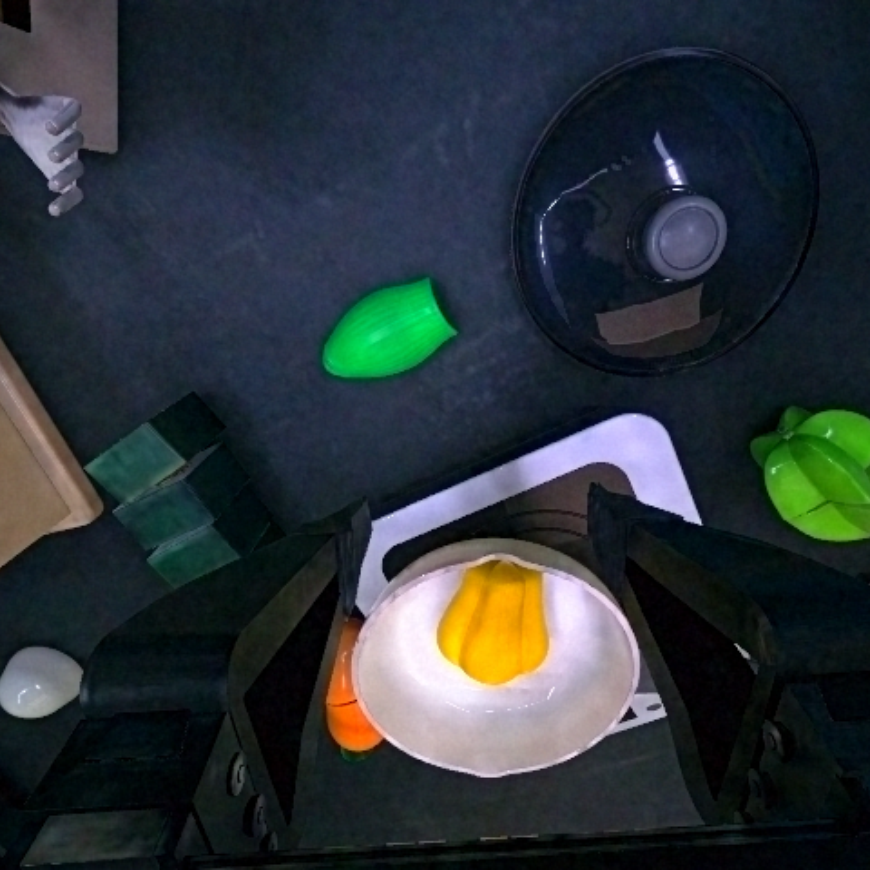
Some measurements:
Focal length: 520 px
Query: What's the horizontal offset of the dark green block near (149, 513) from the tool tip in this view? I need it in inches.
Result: Left by 5.2 in.
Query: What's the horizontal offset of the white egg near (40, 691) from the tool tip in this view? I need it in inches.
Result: Left by 9.1 in.
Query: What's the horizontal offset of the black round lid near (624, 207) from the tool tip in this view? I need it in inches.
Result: Right by 2.2 in.
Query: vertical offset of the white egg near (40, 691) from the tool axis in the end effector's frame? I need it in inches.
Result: Down by 6.6 in.
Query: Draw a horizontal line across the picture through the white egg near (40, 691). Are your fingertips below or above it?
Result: Above.
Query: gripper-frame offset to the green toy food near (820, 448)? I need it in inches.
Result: Right by 5.3 in / down by 0.5 in / forward by 1.7 in.
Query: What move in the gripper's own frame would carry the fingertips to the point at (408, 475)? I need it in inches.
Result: Left by 1.1 in / down by 1.9 in / forward by 3.3 in.
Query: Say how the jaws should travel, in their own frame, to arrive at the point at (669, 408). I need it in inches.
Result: Right by 3.6 in / down by 0.6 in / forward by 3.3 in.
